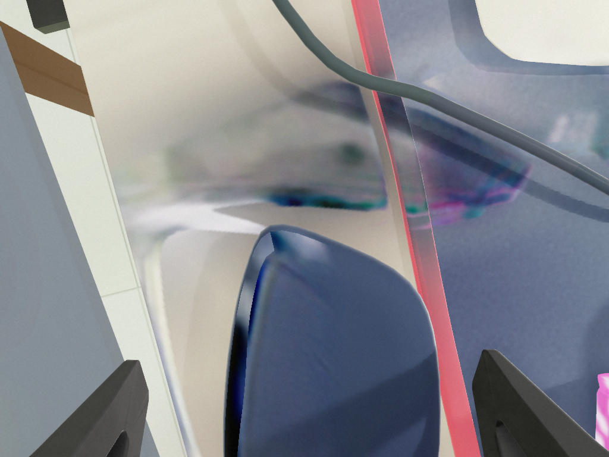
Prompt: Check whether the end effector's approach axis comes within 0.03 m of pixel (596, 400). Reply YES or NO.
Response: NO

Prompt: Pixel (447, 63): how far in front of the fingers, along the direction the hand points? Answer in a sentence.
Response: The forward distance from the fingertips along the approach axis to pixel (447, 63) is 0.054 m.

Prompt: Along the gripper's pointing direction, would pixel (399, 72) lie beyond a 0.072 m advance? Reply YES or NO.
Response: NO

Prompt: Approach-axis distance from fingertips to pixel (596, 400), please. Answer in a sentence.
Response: Projected onto the approach axis, the distance from the fingertips to pixel (596, 400) comes to 0.005 m.

